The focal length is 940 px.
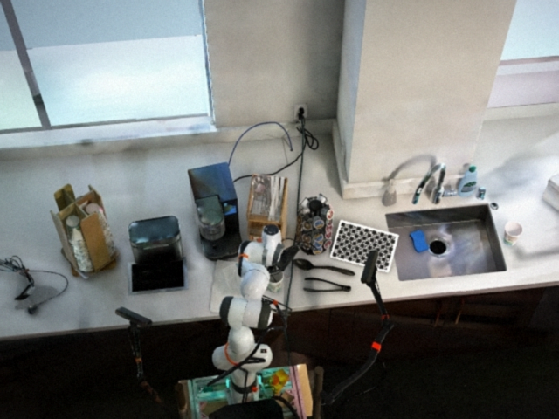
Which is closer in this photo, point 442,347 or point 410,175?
point 410,175

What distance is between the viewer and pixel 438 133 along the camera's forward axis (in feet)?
14.781

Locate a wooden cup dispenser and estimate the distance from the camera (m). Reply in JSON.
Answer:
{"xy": [96, 238], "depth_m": 4.400}

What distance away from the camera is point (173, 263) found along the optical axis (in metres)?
4.667

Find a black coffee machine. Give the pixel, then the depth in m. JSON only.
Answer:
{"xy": [212, 217], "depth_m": 4.400}

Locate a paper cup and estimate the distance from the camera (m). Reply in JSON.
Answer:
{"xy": [515, 230], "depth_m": 4.672}

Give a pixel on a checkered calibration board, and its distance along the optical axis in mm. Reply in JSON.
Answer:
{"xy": [355, 240], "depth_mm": 4662}

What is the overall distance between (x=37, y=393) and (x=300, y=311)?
60.87 inches

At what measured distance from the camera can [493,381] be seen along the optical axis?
5207mm

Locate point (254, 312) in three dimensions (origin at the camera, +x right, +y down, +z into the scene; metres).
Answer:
(-0.100, 0.411, 3.773)

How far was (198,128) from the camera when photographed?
4.977 m

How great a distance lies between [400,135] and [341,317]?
94.4cm

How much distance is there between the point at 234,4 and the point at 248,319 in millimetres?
1451

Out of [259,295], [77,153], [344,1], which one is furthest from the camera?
[77,153]

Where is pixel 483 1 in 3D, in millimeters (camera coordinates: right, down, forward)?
(821, -839, 3797)

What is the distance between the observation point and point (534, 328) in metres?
5.039

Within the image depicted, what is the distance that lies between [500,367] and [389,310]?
3.206 ft

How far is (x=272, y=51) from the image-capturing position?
178.54 inches

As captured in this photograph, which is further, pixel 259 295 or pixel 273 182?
pixel 273 182

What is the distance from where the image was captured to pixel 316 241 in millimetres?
4526

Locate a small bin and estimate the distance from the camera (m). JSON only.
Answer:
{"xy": [155, 235], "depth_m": 4.469}

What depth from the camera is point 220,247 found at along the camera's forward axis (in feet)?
15.230
